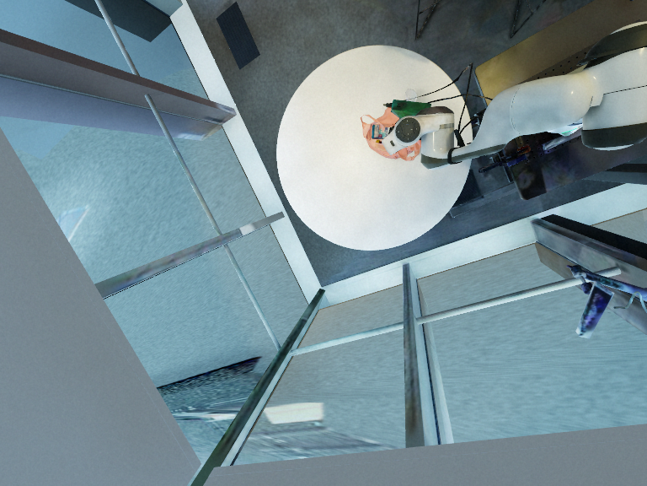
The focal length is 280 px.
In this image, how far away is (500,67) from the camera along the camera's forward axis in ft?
3.629

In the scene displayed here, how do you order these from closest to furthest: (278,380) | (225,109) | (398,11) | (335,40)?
(278,380)
(398,11)
(335,40)
(225,109)

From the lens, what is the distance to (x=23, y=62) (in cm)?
114.1

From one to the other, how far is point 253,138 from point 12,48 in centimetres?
158.4

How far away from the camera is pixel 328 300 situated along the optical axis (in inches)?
108.50

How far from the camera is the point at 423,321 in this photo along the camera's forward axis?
1.588m

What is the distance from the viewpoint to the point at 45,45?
3.828 ft

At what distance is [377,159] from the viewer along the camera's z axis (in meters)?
1.294

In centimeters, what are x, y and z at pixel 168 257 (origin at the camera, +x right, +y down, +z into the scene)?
(-75.0, 7.1, 133.8)

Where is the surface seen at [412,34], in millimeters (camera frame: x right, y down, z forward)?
(647, -1518, 2017)

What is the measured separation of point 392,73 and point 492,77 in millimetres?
398

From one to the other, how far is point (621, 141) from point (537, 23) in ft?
6.490

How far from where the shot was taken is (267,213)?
2681 millimetres

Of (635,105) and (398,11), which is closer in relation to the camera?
(635,105)

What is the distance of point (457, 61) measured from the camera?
1.989 meters

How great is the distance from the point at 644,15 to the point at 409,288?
155.3cm

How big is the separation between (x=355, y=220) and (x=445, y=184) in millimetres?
441

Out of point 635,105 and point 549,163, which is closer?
point 635,105

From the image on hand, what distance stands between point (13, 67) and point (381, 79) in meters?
1.527

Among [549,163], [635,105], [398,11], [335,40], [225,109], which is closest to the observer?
[635,105]

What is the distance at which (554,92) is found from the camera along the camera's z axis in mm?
538

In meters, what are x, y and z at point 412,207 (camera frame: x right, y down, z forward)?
(0.420, -0.165, 1.311)

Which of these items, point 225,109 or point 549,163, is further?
point 225,109
